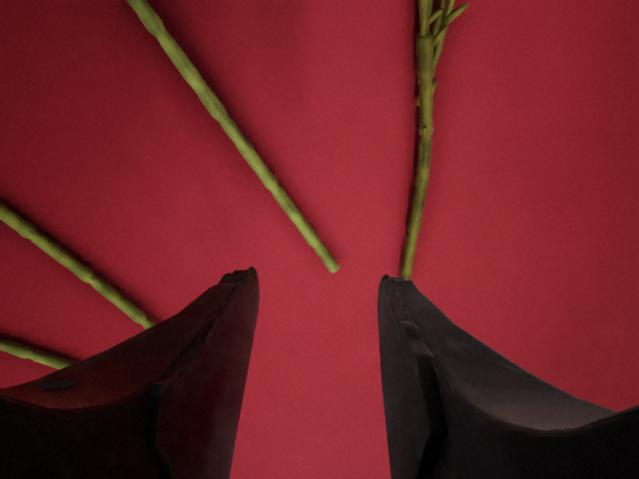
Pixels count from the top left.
Seen from the camera, the spot at (50, 230) lies at a depth of 0.26 m.
Seen from the camera, the spot at (334, 142) lies at a depth of 0.25 m.
The additional distance from the camera to the spot at (270, 26), beyond the spot at (424, 446), is 0.14 m.
